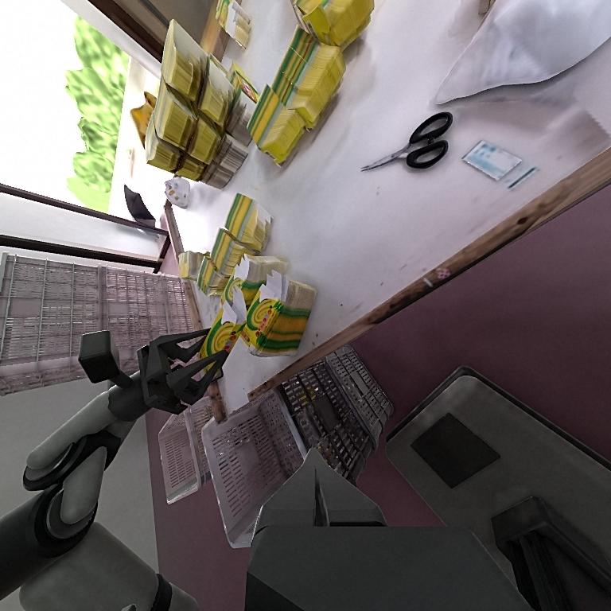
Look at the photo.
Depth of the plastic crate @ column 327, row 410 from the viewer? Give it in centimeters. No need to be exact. 62 centimeters
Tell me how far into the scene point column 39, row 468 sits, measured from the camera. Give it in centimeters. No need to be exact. 19 centimeters
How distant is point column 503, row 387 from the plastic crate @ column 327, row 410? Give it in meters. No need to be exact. 0.66 meters
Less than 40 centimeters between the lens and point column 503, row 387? no
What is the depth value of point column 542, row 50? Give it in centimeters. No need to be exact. 20 centimeters
